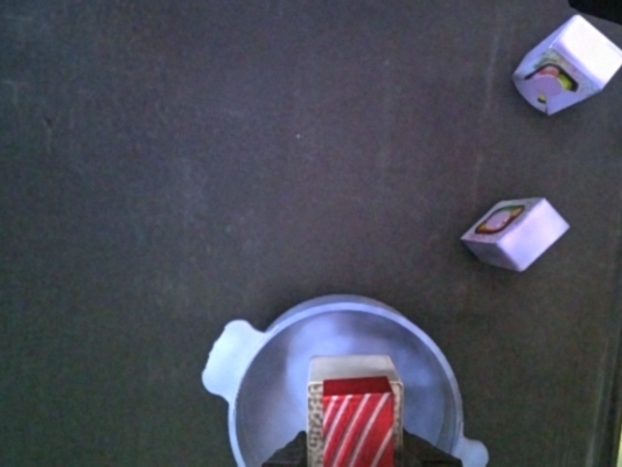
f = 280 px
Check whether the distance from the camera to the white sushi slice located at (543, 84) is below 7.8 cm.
no
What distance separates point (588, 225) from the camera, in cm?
approx. 18.0 cm
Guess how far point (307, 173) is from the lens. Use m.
approx. 0.187 m
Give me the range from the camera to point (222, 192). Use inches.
approx. 7.5 in
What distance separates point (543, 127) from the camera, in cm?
approx. 17.9 cm
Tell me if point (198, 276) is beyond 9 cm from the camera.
yes
